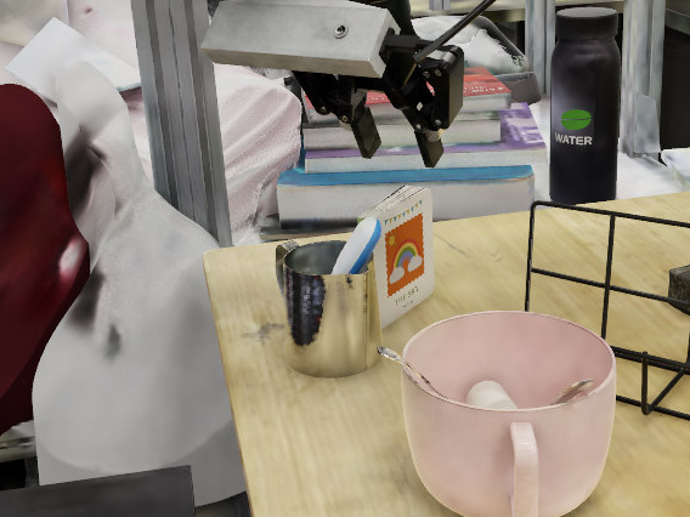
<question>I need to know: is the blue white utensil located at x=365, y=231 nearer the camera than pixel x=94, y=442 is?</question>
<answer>Yep</answer>
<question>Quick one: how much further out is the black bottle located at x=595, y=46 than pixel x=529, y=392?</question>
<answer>480 millimeters</answer>
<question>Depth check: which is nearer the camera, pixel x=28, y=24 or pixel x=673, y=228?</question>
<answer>Pixel x=673, y=228</answer>
